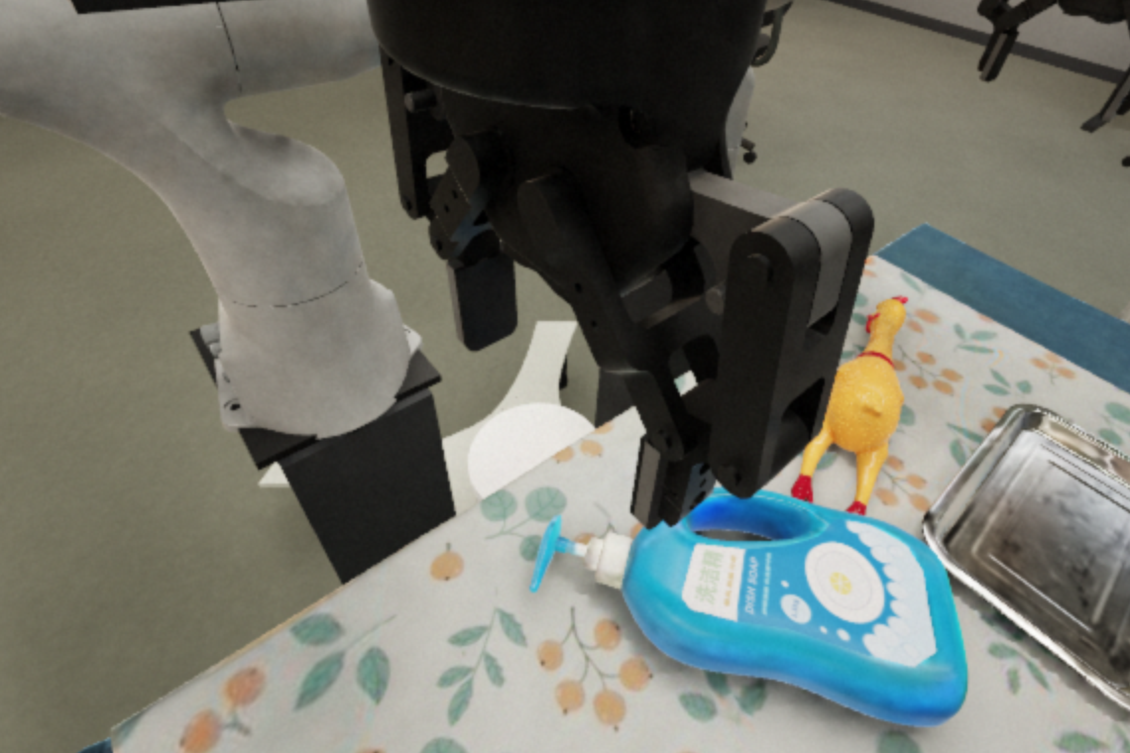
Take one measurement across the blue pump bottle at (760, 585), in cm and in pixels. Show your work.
True size ≈ 22.0 cm
Edges: (630, 549), (963, 642)
Size in pixels = √((963 - 630)² + (642 - 549)²) = 346 px
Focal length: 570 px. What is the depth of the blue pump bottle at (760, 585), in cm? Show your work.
Depth = focal length · true size / size in pixels = 570 · 22.0 / 346 = 36.2 cm
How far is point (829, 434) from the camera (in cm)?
54.5
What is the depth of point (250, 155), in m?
0.37
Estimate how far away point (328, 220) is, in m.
0.42
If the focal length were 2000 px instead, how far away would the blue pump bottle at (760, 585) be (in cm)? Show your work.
Depth = focal length · true size / size in pixels = 2000 · 22.0 / 346 = 127.2 cm
